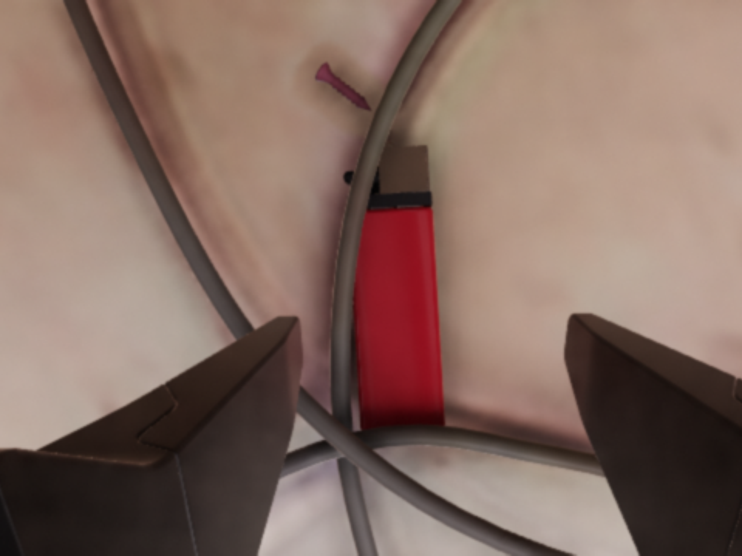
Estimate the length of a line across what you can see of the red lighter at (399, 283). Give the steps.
Real span: about 2.3 cm
Opposite edges: (354, 286), (437, 282)
Apparent span = sqrt((437 - 354)^2 + (286 - 282)^2) = 83 px
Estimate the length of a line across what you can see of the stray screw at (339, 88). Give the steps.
Real span: about 1.5 cm
Opposite edges: (320, 69), (360, 108)
Apparent span = sqrt((360 - 320)^2 + (108 - 69)^2) = 56 px
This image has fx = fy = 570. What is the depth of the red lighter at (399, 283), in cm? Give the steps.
Distance = focal length * real span / apparent span = 570 * 2.3 / 83 = 15.8 cm
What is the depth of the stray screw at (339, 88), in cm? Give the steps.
Distance = focal length * real span / apparent span = 570 * 1.5 / 56 = 15.3 cm
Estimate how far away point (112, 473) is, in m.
0.048
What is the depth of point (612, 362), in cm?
9.0
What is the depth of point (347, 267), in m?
0.154
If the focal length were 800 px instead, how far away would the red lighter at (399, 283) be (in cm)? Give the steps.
Distance = focal length * real span / apparent span = 800 * 2.3 / 83 = 22.2 cm
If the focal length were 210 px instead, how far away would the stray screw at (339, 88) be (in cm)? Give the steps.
Distance = focal length * real span / apparent span = 210 * 1.5 / 56 = 5.6 cm
